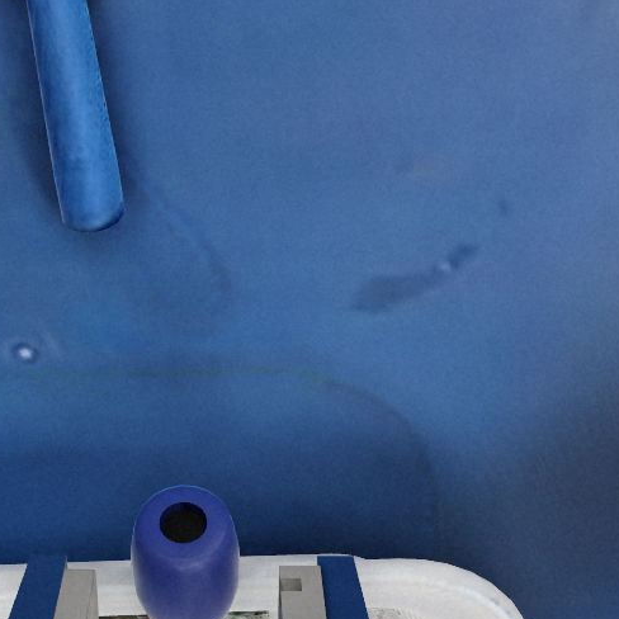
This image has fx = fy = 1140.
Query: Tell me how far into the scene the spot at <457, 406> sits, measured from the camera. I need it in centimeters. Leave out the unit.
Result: 14.1
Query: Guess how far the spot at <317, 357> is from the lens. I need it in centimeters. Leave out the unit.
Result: 13.6
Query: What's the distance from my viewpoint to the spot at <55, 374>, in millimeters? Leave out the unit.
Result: 135
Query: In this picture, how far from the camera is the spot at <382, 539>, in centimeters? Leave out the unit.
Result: 15.3
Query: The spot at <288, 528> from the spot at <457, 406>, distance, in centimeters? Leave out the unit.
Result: 2.9
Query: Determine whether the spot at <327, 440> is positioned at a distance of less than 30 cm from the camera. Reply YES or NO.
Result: YES.
